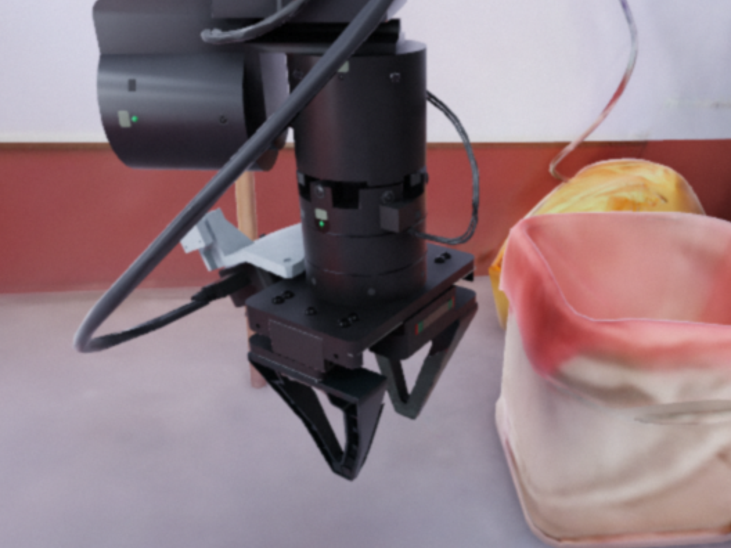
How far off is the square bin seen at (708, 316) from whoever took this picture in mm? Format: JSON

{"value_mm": 556}

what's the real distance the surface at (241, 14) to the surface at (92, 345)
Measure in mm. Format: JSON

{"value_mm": 133}

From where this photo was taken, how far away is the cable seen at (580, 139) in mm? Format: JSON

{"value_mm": 730}

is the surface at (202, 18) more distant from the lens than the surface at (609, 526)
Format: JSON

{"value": false}

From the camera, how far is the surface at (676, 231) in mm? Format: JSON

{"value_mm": 562}

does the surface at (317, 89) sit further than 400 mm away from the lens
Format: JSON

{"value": false}

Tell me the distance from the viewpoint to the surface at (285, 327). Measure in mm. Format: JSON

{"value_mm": 289}

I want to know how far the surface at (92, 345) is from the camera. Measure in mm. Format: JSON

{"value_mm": 254}

